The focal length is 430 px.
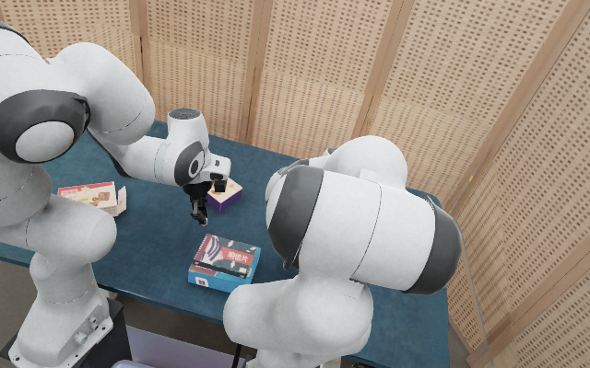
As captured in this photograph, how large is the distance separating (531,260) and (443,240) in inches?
52.08

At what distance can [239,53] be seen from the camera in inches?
69.13

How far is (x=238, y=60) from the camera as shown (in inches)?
69.91

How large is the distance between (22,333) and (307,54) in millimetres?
1297

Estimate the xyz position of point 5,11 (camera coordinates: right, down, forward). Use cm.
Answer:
(-102.6, -61.4, 151.3)

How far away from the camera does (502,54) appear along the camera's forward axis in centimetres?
143.7

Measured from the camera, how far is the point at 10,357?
92.0 cm

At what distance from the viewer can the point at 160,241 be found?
1.224 m

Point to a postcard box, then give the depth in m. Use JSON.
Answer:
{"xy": [222, 261], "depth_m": 1.114}

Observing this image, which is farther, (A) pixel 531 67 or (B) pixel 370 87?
(B) pixel 370 87

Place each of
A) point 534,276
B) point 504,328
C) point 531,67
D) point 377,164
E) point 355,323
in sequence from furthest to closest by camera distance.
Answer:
point 504,328 > point 534,276 > point 531,67 > point 377,164 > point 355,323

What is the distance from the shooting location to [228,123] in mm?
1999

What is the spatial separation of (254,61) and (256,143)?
0.422 m

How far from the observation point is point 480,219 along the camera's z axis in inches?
68.52

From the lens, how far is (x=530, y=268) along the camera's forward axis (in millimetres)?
1546

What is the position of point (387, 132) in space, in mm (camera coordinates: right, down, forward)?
(387, -218, 1780)

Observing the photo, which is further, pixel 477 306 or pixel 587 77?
pixel 477 306

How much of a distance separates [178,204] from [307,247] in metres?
0.971
